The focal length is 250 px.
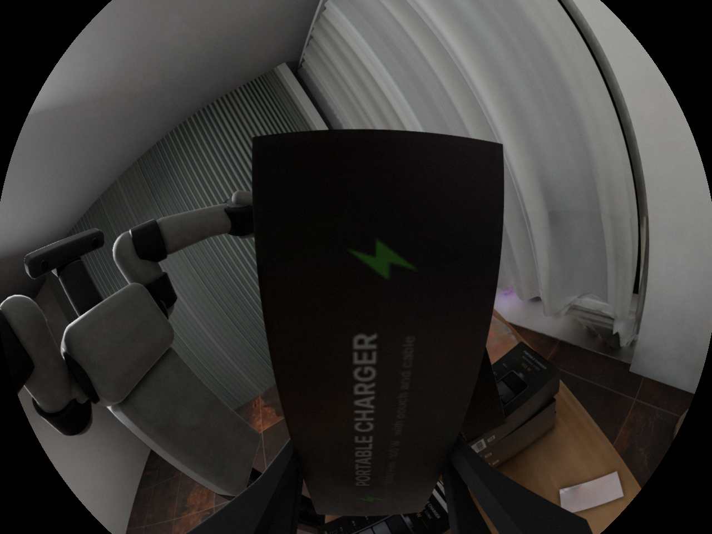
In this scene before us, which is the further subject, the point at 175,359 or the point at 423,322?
the point at 175,359

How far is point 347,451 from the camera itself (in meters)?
0.07

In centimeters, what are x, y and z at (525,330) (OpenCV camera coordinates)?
(109.6, 40.9, 132.2)

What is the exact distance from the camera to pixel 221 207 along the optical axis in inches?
18.47

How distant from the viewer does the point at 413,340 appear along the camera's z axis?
0.203 feet

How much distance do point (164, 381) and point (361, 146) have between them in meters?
0.46

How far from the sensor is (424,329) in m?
0.06

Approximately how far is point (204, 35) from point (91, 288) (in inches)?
66.95

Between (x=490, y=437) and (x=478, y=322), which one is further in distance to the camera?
(x=490, y=437)

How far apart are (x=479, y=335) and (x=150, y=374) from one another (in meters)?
0.45

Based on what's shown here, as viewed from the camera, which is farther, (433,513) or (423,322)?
(433,513)

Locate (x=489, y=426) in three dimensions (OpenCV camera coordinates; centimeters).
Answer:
(17.6, 21.1, 25.0)

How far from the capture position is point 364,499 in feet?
0.28

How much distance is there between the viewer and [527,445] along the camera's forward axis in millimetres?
308

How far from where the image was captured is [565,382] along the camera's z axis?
2.801 ft

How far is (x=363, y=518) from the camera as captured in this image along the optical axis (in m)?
0.22

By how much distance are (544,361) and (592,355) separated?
116.6 centimetres
